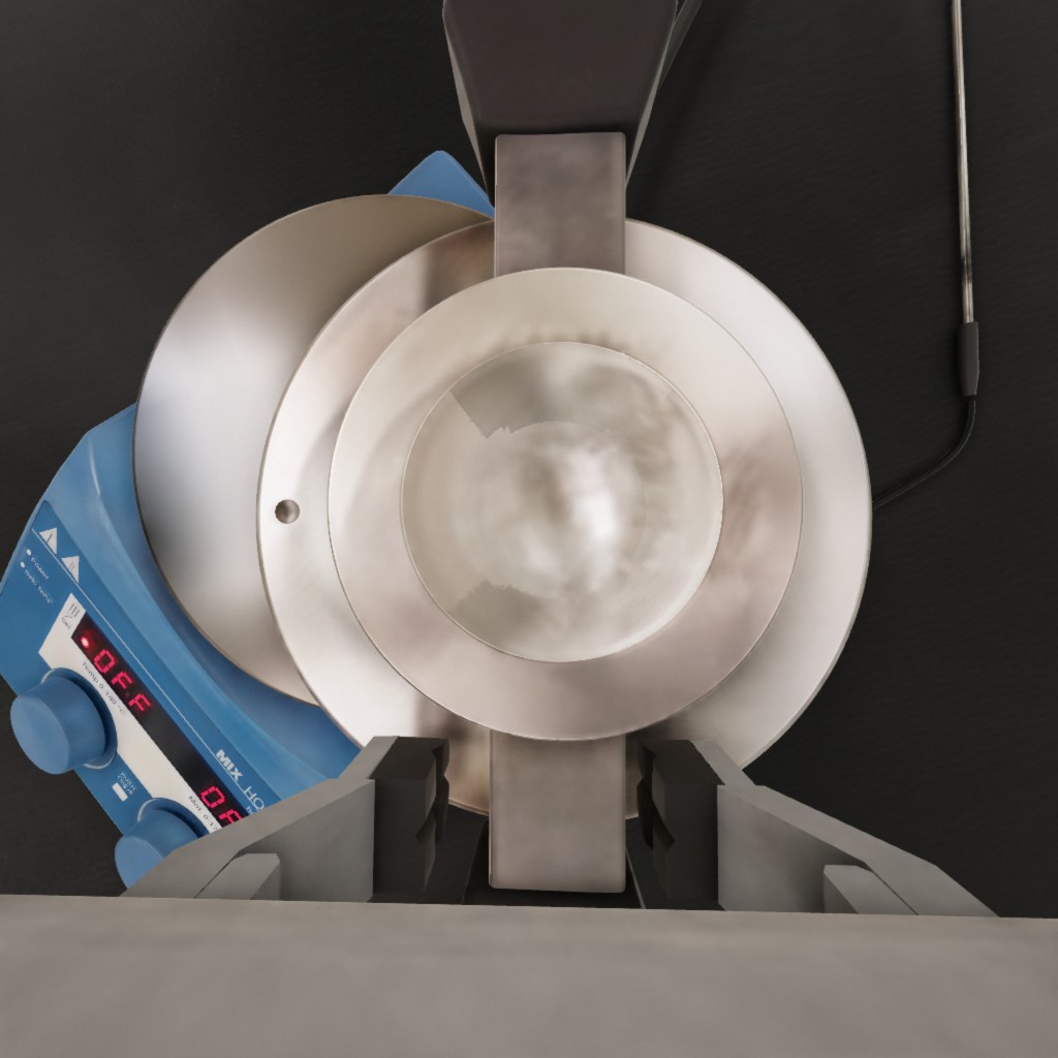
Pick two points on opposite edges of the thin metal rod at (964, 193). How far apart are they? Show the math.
Physical size ≈ 17.5 cm
Opposite edges: (961, 16), (969, 397)
Size in pixels = √((969 - 961)² + (397 - 16)²) = 381 px
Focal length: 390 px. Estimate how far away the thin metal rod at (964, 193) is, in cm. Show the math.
Depth = focal length · physical size / size in pixels = 390 · 17.5 / 381 = 17.9 cm
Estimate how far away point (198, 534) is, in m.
0.104
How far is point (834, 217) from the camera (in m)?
0.181
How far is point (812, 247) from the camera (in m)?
0.181
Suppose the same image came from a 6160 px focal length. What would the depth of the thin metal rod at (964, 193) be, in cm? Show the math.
Depth = focal length · physical size / size in pixels = 6160 · 17.5 / 381 = 282.9 cm
